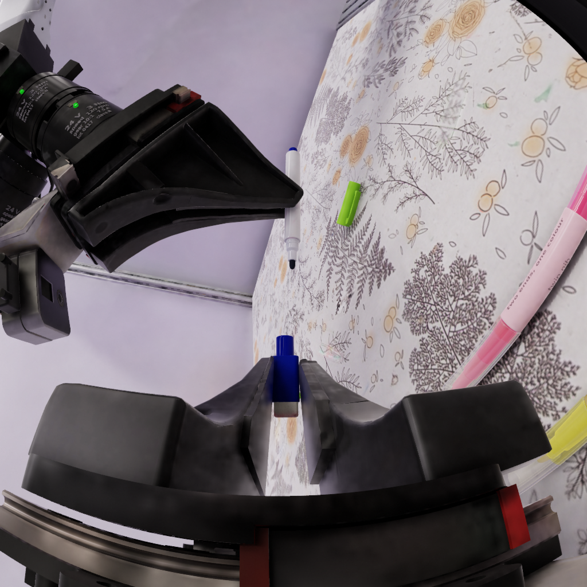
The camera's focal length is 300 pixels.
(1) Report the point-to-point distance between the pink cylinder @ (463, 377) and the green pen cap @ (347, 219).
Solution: 19.0 centimeters
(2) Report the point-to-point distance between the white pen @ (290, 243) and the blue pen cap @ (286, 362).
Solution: 6.4 centimeters
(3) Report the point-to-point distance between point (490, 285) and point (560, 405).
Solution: 6.0 centimeters
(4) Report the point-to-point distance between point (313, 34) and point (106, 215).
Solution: 65.6 centimeters
